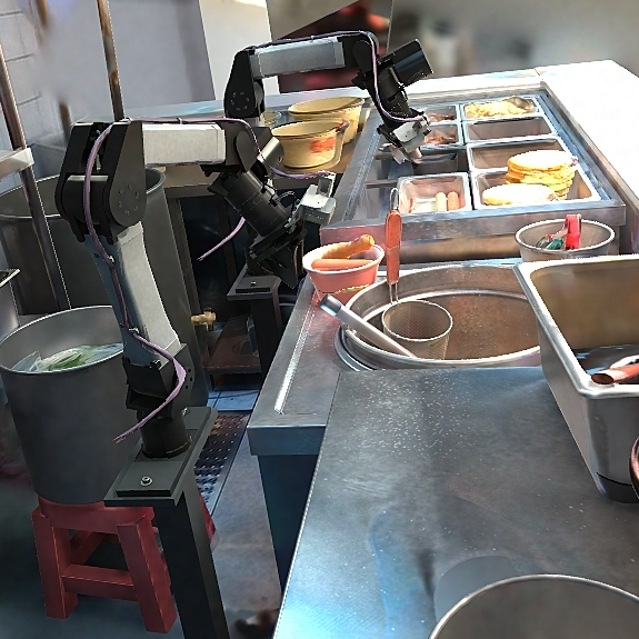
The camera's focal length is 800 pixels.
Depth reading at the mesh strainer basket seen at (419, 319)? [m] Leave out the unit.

1.60

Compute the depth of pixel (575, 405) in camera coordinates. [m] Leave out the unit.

0.80

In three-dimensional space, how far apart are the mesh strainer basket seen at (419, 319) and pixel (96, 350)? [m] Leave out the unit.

0.84

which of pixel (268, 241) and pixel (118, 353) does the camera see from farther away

pixel (118, 353)

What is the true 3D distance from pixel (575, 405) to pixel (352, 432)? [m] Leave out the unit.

0.26

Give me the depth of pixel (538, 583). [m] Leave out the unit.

0.55

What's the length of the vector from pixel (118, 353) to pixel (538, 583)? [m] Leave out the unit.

1.29

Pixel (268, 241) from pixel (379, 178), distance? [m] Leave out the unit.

1.32

